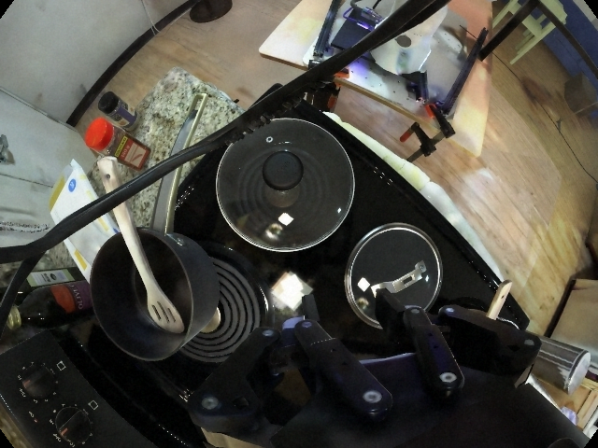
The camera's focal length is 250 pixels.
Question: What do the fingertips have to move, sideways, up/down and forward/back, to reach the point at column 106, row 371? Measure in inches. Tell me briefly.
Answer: Roughly 13.8 inches left, 8.2 inches down and 4.4 inches forward.

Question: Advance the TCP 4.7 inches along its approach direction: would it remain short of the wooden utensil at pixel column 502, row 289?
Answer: No

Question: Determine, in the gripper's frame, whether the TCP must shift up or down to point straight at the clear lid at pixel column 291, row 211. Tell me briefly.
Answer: Shift up.

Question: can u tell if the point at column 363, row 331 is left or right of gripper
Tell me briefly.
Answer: I'd say right.

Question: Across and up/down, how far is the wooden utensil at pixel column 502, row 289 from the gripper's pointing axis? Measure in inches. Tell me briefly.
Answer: Shift 9.1 inches right and 1.5 inches down.

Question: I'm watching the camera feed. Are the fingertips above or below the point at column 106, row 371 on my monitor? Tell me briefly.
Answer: In the 2D image, the fingertips are above the point at column 106, row 371.

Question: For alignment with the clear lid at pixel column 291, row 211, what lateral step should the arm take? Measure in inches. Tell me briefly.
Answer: That's 1.3 inches left.

